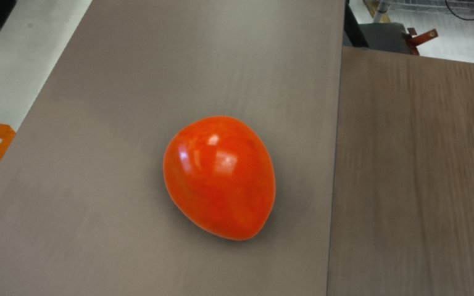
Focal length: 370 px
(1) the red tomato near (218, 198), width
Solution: 46 mm.
